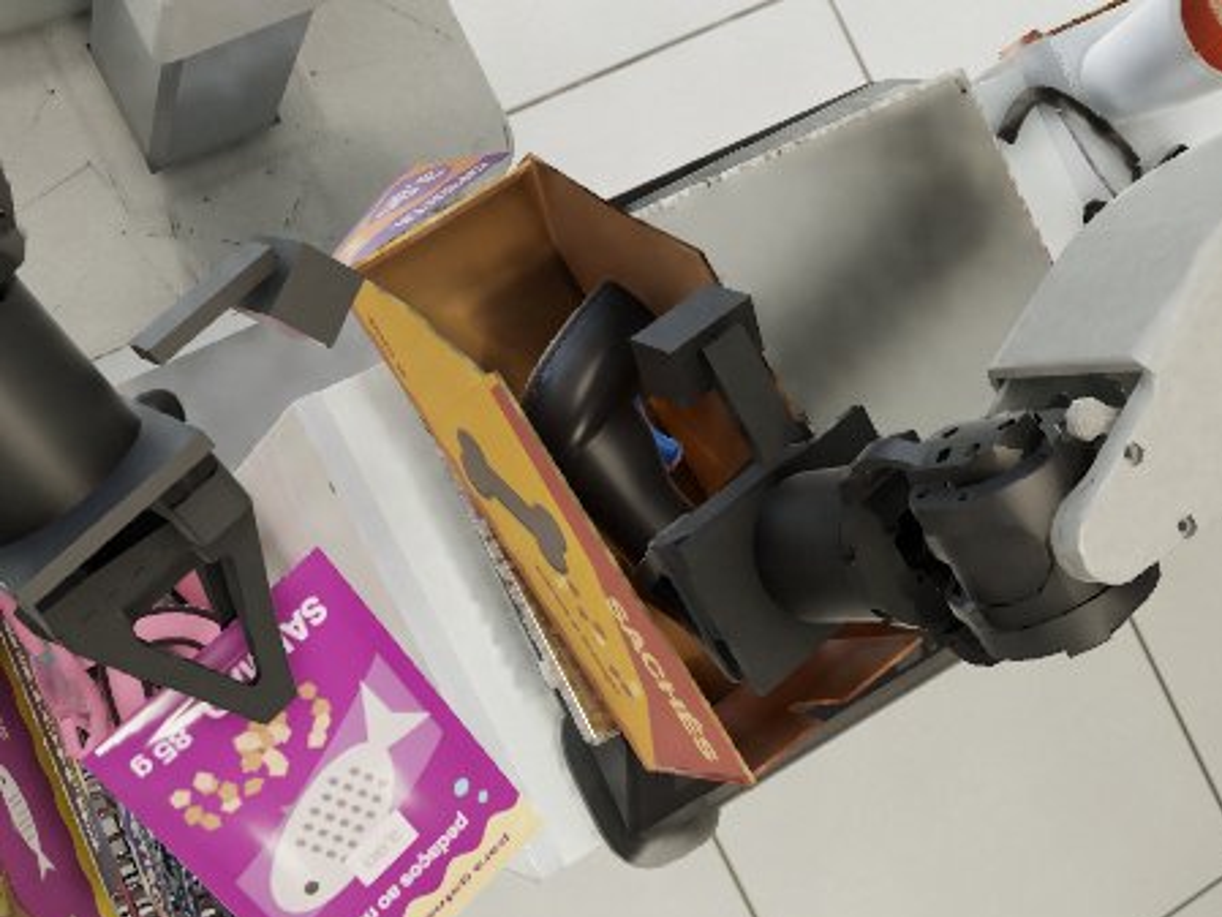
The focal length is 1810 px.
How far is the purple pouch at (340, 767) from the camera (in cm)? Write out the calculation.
Actual size ≈ 9.6 cm
Edge pixels: (213, 895), (428, 680)
Size in pixels = √((428 − 213)² + (895 − 680)²) = 304 px
Depth = focal length × actual size ÷ size in pixels = 1810 × 9.6 ÷ 304 = 57.2 cm
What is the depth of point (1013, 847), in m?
2.04
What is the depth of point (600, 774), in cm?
94.9
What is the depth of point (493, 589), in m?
0.97
